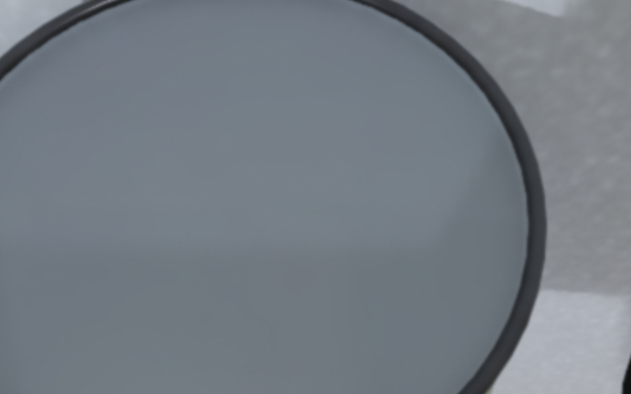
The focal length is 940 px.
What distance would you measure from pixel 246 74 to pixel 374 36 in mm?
18

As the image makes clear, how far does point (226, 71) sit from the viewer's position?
0.121 metres

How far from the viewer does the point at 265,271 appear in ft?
0.350

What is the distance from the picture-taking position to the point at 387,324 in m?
0.103

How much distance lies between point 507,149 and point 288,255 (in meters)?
0.030

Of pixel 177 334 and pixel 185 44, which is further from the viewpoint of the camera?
pixel 185 44

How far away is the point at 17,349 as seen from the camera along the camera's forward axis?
10.3 cm

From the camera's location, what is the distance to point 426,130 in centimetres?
11.6

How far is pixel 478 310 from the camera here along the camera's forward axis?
0.104 m

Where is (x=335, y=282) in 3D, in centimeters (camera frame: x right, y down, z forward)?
(0.2, 1.0, 10.6)

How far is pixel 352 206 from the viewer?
11.1 cm

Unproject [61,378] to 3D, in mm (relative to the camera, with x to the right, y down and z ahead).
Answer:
(-27, 19, 101)

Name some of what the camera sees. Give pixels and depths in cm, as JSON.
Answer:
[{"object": "green tin can", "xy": [327, 165], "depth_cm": 11.4}]

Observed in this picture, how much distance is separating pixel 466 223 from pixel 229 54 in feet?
0.126

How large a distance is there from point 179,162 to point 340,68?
24mm

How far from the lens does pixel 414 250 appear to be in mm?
108
